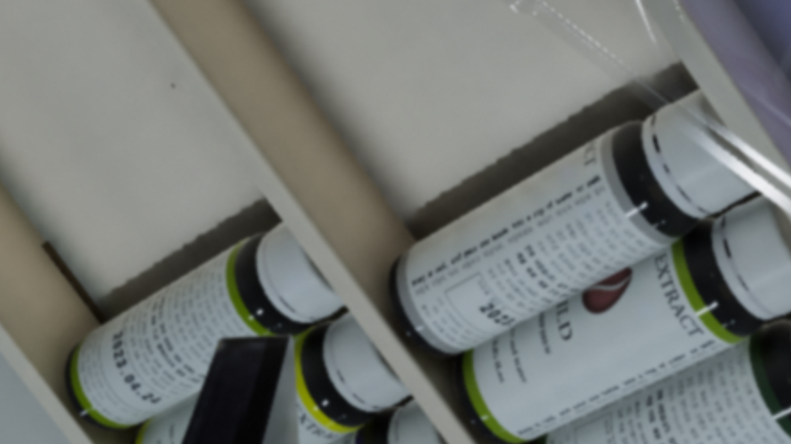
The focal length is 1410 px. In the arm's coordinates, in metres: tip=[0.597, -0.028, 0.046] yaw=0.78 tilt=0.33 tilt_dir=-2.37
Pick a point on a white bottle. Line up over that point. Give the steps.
White bottle: pixel (109, 394)
Going straight down, the gripper lands at: (691, 131)
Offset right in the picture ~ -0.131 m
Offset up in the picture ~ -0.100 m
Picture right, in the arm's axes = (cos(yaw), sin(yaw)) = (cos(0.78), sin(0.78)) = (0.711, 0.703)
Picture up, in the arm's axes = (-sin(yaw), cos(yaw)) = (-0.703, 0.711)
Move = offset right * picture right + offset up * picture up = -0.131 * (0.711, 0.703) + (-0.100) * (-0.703, 0.711) = (-0.023, -0.163) m
Target = tip + move = (0.597, -0.028) + (-0.023, -0.163) = (0.574, -0.191) m
Distance to move = sqrt((-0.023)**2 + (-0.163)**2) = 0.165 m
Lined up before moving (within 0.02 m)? 0.165 >= 0.02, so no
